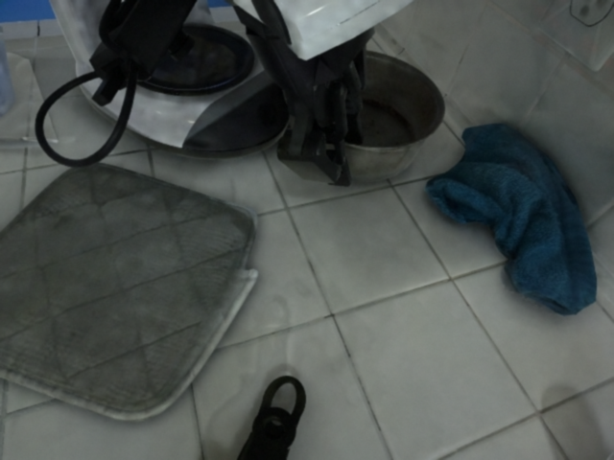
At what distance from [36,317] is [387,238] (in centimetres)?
27.8

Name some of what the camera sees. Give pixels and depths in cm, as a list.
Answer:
- black measuring cup (275,385): 22.4 cm
- black utensil (255,447): 19.5 cm
- blue cloth (548,234): 32.4 cm
- gray pot holder (153,293): 27.8 cm

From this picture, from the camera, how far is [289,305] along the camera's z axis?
0.975 feet

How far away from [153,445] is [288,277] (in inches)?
5.75

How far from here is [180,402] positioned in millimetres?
250

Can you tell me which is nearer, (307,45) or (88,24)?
(307,45)

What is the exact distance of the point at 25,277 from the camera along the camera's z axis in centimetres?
27.8

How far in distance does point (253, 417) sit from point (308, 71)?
0.724 ft

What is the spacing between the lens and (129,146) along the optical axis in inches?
15.21

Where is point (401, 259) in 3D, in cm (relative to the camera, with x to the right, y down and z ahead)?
(8.3, 2.6, 33.2)

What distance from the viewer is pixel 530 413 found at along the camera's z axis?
26.5cm

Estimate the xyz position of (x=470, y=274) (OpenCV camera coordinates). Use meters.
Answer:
(0.143, 0.039, 0.329)

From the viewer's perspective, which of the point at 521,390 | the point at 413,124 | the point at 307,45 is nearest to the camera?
the point at 307,45

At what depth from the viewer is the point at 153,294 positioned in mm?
278

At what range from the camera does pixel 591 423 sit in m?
0.264

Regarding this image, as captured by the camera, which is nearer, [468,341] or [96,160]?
[96,160]

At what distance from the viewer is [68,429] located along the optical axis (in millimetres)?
236

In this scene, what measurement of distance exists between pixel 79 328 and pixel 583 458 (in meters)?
0.349
